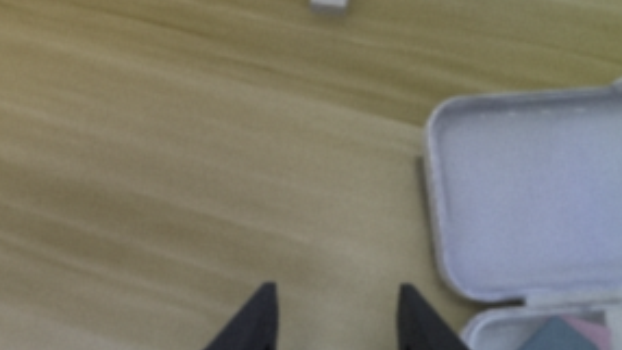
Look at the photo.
Input: Depth to the surface at (590,157), please. Reply in plain English.
Output: In camera coordinates, the surface at (590,157) has a depth of 0.194 m.
Input: Give me the depth of the surface at (514,344). Reply in plain English.
Output: The depth of the surface at (514,344) is 0.171 m.
Input: The surface at (594,225) closer than 0.33 m to the lens?
Output: Yes.
Input: Roughly how far is the surface at (594,301) from the surface at (590,157) in the actual scene? Reply in plain English.
Output: The straight-line distance between the surface at (594,301) and the surface at (590,157) is 0.068 m.
Input: I want to know how far the surface at (616,329) is from the camera. Reply in plain English.
Output: The estimated depth of the surface at (616,329) from the camera is 0.161 m.
Input: Compute the depth of the surface at (446,203) in camera coordinates. Reply in plain English.
Output: The surface at (446,203) appears at a camera distance of 0.194 m.
Input: Please report the distance between the lens and the surface at (594,301). Reply in plain English.
Output: The surface at (594,301) appears at a camera distance of 0.169 m.
